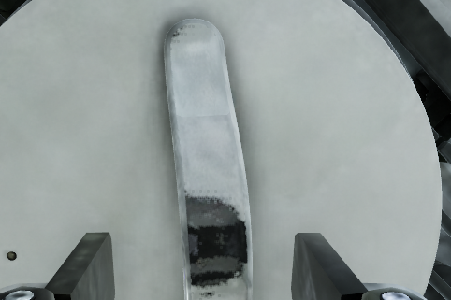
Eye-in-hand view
Input: After going 33 millimetres forward, am I still short of the point at <179, 173>?
Output: No
Input: How far left or right should I steer the arm to line up with the hob grate at <438, 60>? (Unit: millimetres)
Output: Right: 158 millimetres
Input: How far does the TCP still need to travel forward to reach the level of the hob grate at <438, 60>? (Unit: millimetres)
Output: Around 189 millimetres
Input: how much left or right till im lined up with the point at <179, 173>
(Unit: millimetres)
Output: Left: 8 millimetres
